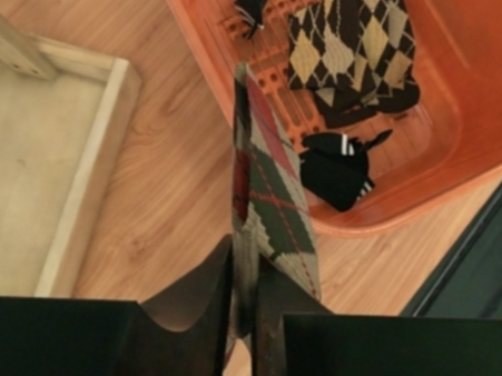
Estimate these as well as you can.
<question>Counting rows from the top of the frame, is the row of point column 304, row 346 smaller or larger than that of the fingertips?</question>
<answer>larger</answer>
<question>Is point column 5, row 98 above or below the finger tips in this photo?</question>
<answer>above</answer>
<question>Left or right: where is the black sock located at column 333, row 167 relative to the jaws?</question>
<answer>right</answer>
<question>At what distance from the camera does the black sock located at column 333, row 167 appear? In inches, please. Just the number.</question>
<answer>17.4</answer>
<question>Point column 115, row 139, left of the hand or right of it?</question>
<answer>left</answer>
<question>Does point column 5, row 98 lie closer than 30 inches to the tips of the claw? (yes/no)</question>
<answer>yes</answer>
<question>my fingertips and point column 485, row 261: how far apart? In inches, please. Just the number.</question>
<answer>16.3</answer>
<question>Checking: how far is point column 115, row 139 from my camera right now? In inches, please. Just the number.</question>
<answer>17.2</answer>
